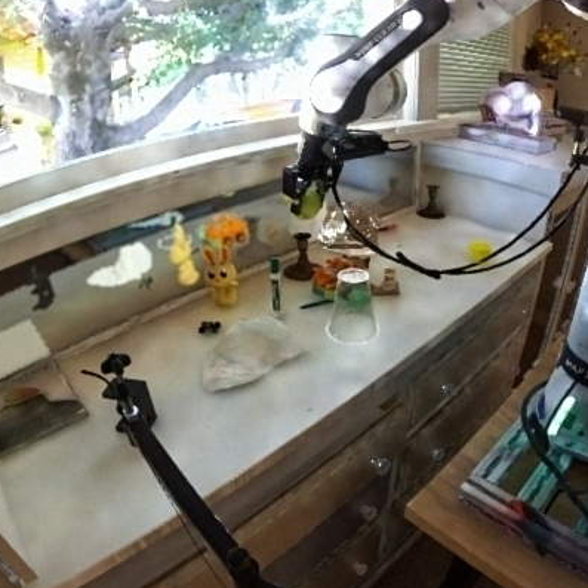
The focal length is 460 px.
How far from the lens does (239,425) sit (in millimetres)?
630

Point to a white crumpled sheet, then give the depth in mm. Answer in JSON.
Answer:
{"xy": [234, 365], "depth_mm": 741}

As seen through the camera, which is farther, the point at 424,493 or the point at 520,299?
the point at 520,299

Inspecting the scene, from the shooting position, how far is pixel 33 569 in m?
0.401

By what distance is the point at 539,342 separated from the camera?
1.635 m

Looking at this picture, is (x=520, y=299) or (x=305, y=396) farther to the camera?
(x=520, y=299)

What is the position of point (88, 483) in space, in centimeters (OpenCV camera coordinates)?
(-27.8, 24.8, 53.7)

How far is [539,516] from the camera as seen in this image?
490 millimetres

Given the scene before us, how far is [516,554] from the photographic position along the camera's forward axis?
486 mm

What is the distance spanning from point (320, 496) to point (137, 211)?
0.599 m

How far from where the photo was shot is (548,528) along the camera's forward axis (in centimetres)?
48.2

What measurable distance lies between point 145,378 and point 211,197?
0.392 m

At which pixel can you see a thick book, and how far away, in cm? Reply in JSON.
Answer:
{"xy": [505, 139], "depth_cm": 128.2}

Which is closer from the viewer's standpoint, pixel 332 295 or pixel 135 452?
pixel 135 452

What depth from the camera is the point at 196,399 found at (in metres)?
0.684

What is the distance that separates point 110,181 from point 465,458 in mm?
765

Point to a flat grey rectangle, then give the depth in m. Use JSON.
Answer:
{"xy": [21, 418], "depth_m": 0.625}

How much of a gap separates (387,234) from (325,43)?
64.0 centimetres

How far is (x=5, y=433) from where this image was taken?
1.951 feet

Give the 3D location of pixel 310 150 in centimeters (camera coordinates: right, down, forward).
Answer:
(2.8, -25.7, 79.8)

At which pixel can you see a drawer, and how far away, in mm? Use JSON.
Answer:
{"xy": [422, 384], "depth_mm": 860}
